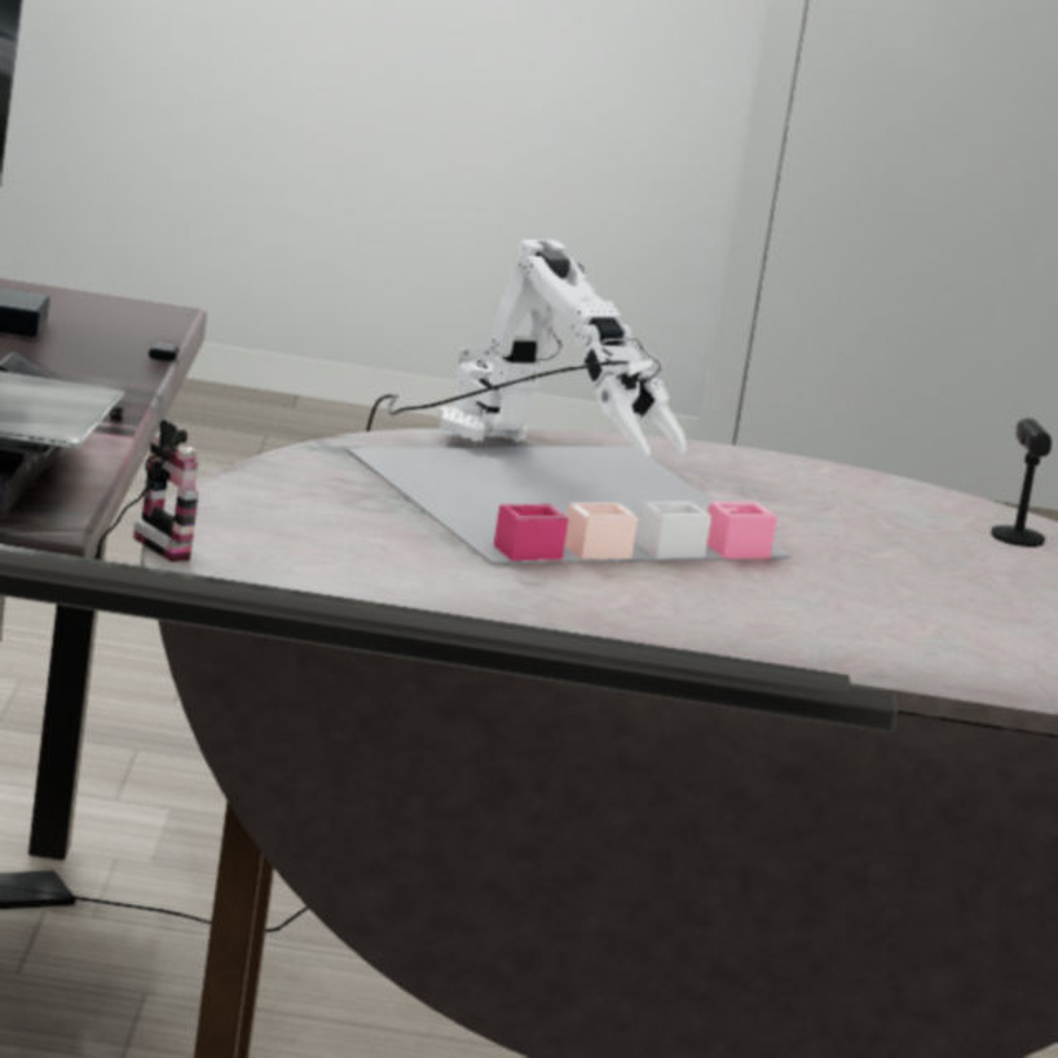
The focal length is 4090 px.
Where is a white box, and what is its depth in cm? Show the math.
Pixel: (680, 536)
Endpoints: (638, 529), (709, 529)
Span in pixels = 709 − 638 = 71 px
Physical span ≈ 8.0 cm
Depth = focal length × physical span / span in pixels = 4090 × 8.0 / 71 = 460.8 cm
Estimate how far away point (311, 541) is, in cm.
443.0
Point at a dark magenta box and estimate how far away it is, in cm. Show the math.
Pixel: (541, 531)
Endpoints: (495, 531), (567, 531)
Span in pixels = 567 − 495 = 72 px
Physical span ≈ 7.8 cm
Depth = focal length × physical span / span in pixels = 4090 × 7.8 / 72 = 443.1 cm
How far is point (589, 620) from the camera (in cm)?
431.2
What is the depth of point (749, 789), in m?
4.283
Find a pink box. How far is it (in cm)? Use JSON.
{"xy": [729, 519], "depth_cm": 455.8}
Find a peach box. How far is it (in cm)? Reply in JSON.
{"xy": [594, 539], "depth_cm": 448.8}
